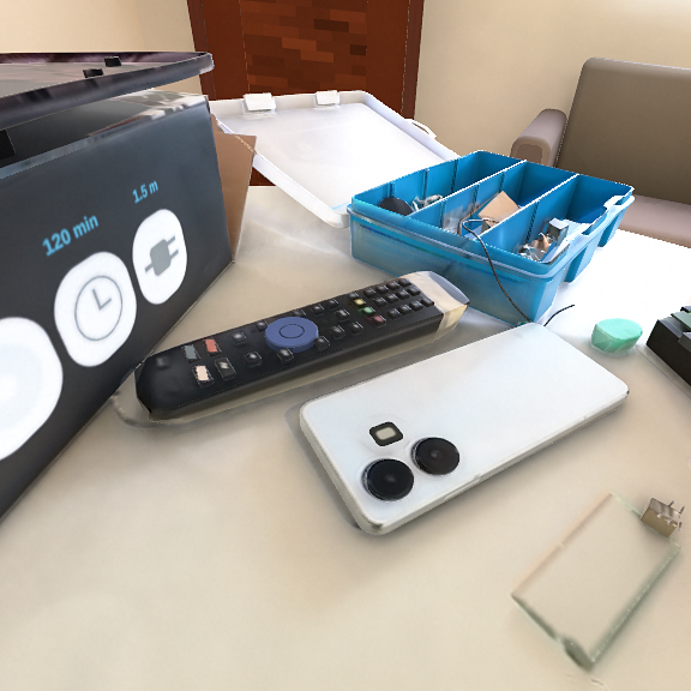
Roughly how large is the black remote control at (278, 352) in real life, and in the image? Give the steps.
Real size: about 18.2 cm
Edge pixels: (137, 397), (464, 294)
Apparent size = sqrt((464 - 137)^2 + (397 - 294)^2) = 343 px
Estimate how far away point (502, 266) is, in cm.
28.4
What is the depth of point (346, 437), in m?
0.204
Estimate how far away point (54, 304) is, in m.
0.182
